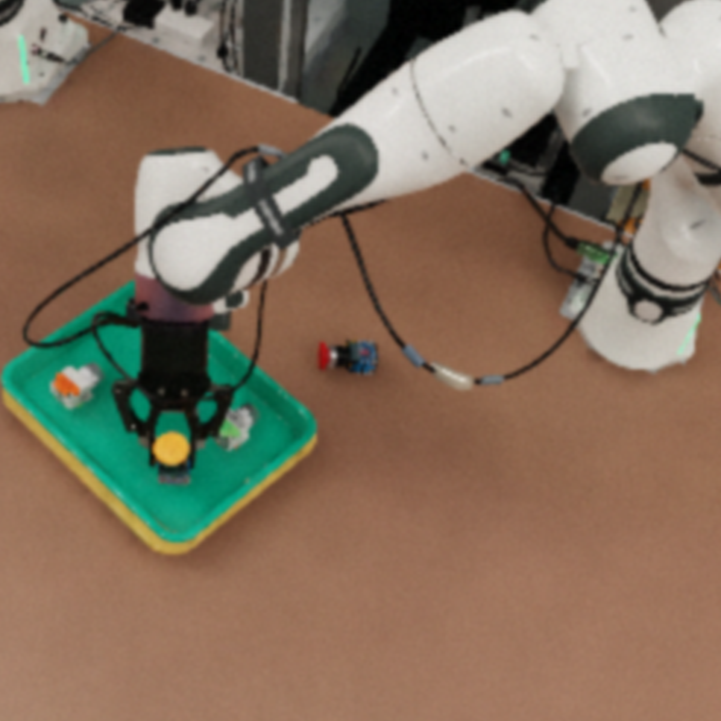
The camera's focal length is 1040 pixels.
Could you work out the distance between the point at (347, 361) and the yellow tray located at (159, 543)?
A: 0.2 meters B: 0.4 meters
B: 0.4 meters
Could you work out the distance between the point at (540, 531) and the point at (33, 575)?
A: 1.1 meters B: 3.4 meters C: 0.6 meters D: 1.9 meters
C: 0.6 meters
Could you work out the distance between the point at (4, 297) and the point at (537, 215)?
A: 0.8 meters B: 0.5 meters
A: 0.8 meters
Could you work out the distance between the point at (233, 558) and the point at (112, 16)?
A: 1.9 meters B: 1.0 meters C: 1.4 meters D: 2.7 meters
A: 1.9 meters
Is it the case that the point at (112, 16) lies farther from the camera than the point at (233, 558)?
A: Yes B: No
A: Yes
